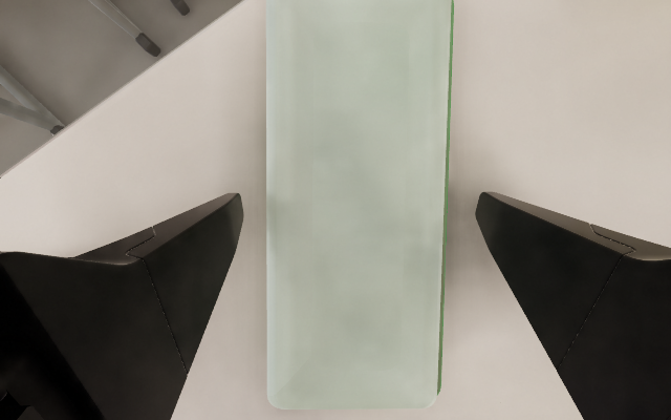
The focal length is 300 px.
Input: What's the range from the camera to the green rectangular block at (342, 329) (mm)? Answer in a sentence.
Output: The distance between the lens and the green rectangular block at (342, 329) is 106 millimetres.
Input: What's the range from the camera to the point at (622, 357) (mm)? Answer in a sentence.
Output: The distance between the lens and the point at (622, 357) is 63 millimetres.
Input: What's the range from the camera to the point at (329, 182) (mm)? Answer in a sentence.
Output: The distance between the lens and the point at (329, 182) is 103 millimetres.
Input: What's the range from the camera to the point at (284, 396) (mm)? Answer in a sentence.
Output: The distance between the lens and the point at (284, 396) is 108 millimetres.
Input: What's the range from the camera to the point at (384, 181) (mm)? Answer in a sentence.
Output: The distance between the lens and the point at (384, 181) is 103 millimetres.
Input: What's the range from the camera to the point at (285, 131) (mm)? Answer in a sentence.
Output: The distance between the lens and the point at (285, 131) is 102 millimetres.
